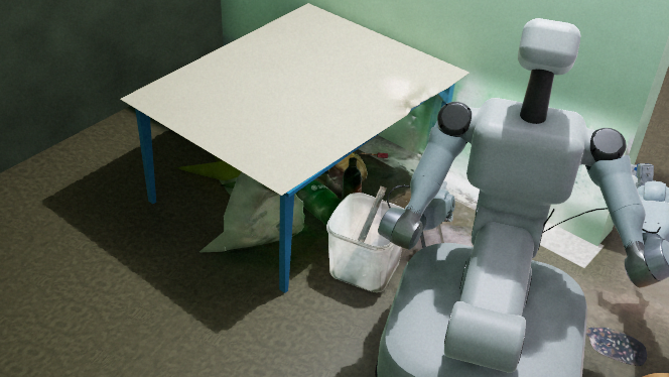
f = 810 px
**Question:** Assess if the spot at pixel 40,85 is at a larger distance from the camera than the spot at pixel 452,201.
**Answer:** Yes.

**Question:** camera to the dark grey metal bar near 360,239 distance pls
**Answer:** Approximately 2.86 m.

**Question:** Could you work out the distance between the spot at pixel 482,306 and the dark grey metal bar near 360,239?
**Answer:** Approximately 0.74 m.

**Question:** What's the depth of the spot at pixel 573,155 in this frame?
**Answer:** Approximately 2.20 m.

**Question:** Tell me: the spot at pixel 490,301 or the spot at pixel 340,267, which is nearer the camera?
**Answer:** The spot at pixel 490,301.

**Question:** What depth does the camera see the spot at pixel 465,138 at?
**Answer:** Approximately 2.33 m.

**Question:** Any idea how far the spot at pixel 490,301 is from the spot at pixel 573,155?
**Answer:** Approximately 0.45 m.

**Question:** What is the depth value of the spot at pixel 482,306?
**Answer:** Approximately 2.20 m.

